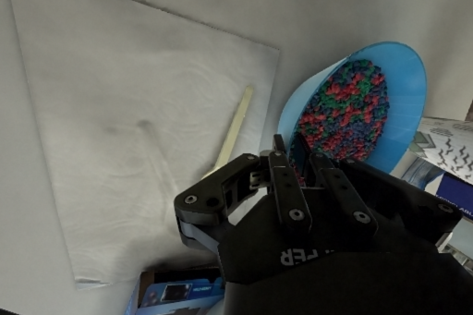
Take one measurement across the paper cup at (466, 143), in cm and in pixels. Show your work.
Real span ≈ 8.0 cm
Edge pixels: (462, 179), (469, 121)
Span in pixels = √((469 - 462)² + (179 - 121)²) = 58 px
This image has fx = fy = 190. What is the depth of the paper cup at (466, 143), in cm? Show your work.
Depth = focal length × real span / span in pixels = 190 × 8.0 / 58 = 26.2 cm
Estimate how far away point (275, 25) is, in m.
0.170
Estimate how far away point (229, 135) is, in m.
0.189
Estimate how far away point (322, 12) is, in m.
0.182
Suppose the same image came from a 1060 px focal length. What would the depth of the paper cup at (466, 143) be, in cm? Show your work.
Depth = focal length × real span / span in pixels = 1060 × 8.0 / 58 = 146.2 cm
